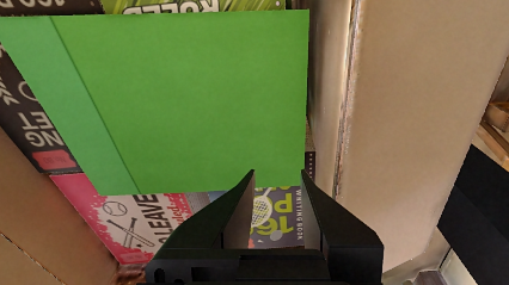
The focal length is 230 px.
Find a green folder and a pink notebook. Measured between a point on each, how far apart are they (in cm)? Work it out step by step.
Green folder: pixel (146, 137), depth ≈ 24.4 cm
Pink notebook: pixel (136, 216), depth ≈ 31.5 cm
Offset in the image plane ≈ 12.7 cm
Depth offset = 31.5 - 24.4 = 7.1 cm
Straight-line distance = sqrt(offset in the image plane^2 + depth offset^2) = sqrt(12.7^2 + 7.1^2) = 14.5 cm
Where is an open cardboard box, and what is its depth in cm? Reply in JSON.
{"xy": [398, 160], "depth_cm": 21.9}
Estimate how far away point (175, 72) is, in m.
0.209
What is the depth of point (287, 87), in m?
0.225
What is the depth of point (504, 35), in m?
0.192
